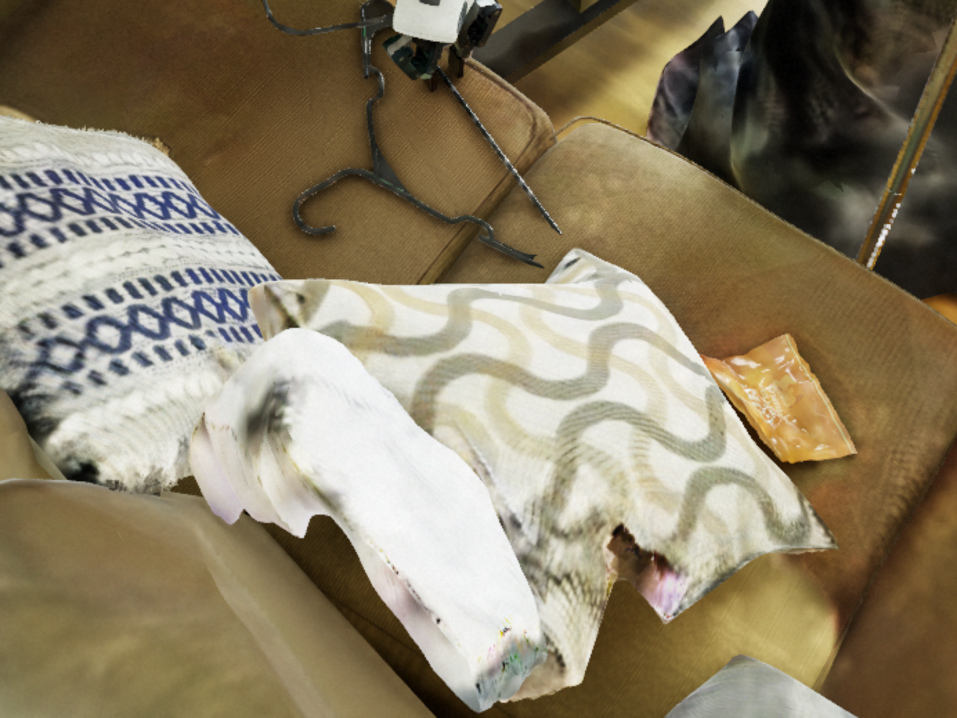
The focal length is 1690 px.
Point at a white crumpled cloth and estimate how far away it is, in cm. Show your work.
Pixel: (295, 426)
Opposite edges: (226, 382), (536, 665)
Size in the image = sqrt((536 - 226)^2 + (665 - 382)^2) = 420 px
Actual size: about 32.6 cm
Distance = focal length * actual size / size in the image = 1690 * 32.6 / 420 = 131.2 cm
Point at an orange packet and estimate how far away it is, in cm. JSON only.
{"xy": [798, 415], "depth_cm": 168.6}
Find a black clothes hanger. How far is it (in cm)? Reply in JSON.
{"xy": [382, 175], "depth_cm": 180.4}
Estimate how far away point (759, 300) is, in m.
1.765
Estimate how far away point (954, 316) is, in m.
2.353
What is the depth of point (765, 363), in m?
1.713
